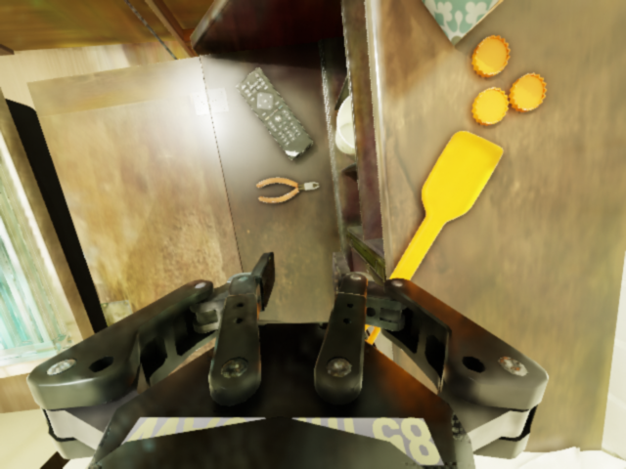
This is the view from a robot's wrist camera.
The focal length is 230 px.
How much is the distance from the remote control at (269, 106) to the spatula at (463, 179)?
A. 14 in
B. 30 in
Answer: A. 14 in
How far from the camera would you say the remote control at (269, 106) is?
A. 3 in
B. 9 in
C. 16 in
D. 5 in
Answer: C. 16 in
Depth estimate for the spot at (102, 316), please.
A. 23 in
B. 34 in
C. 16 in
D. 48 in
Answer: A. 23 in
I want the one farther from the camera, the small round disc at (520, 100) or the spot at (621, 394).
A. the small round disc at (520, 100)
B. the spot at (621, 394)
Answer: B. the spot at (621, 394)
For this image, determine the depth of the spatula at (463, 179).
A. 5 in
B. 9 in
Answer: B. 9 in
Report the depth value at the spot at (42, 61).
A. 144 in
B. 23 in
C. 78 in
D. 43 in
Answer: D. 43 in
